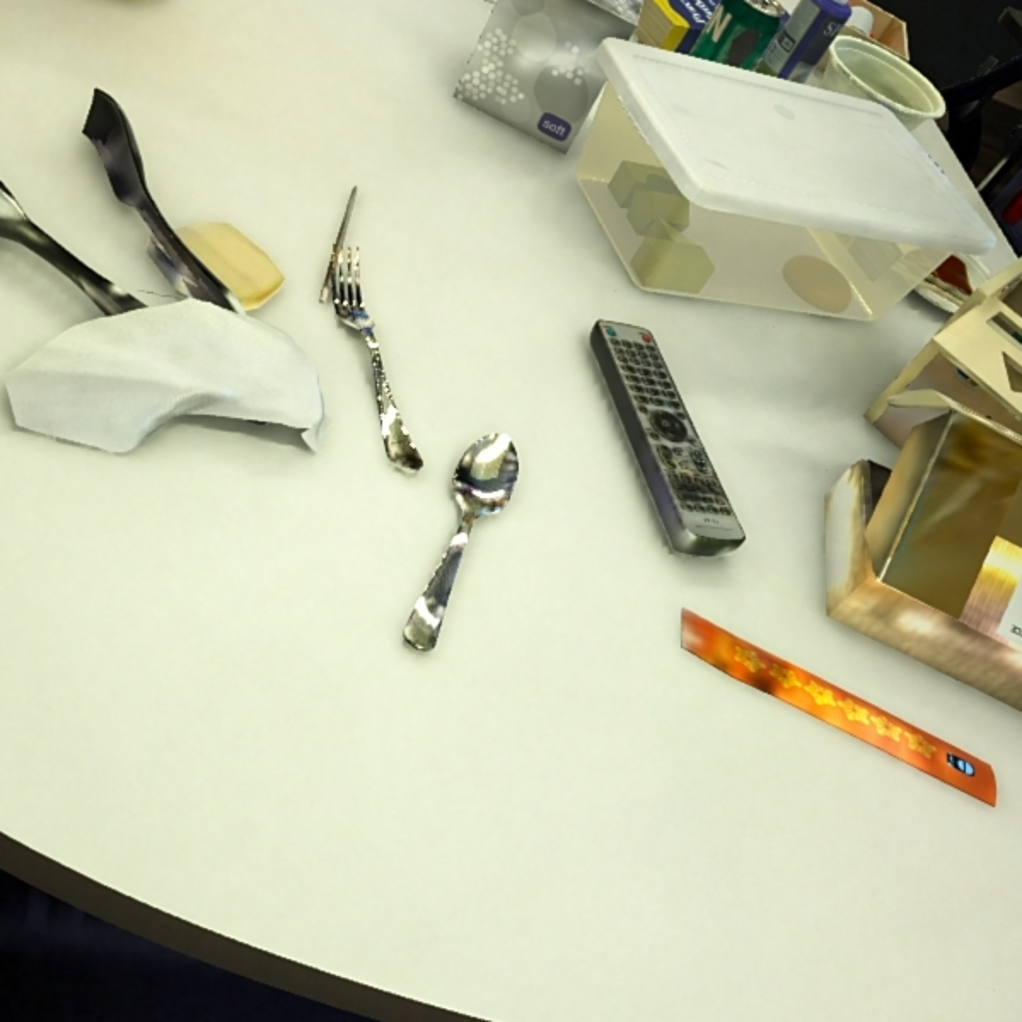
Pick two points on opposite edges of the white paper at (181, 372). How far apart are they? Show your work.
Physical size ≈ 17.1 cm
Edges: (5, 372), (316, 372)
Size in the image = 316 - 5 = 311 px
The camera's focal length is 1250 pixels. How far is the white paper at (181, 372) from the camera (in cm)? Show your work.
Depth = focal length * physical size / size in the image = 1250 * 17.1 / 311 = 68.7 cm
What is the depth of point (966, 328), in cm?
88.7
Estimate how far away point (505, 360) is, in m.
0.863
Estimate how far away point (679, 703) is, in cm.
71.0
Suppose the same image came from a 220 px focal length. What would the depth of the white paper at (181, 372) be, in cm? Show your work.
Depth = focal length * physical size / size in the image = 220 * 17.1 / 311 = 12.1 cm
